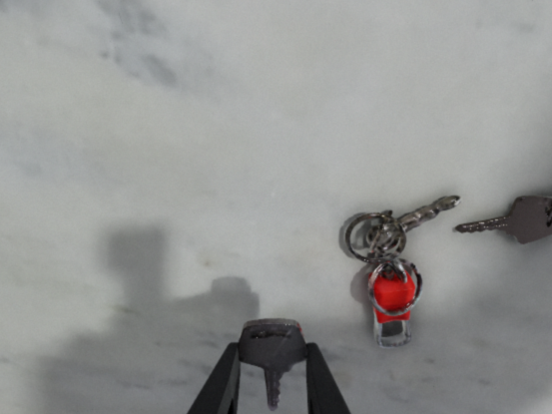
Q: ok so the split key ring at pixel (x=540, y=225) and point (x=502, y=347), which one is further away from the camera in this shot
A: point (x=502, y=347)
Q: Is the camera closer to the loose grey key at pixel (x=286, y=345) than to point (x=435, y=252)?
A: yes
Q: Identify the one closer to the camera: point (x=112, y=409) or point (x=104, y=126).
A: point (x=104, y=126)
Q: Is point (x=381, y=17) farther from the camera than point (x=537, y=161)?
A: no
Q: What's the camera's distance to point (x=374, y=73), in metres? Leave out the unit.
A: 0.112
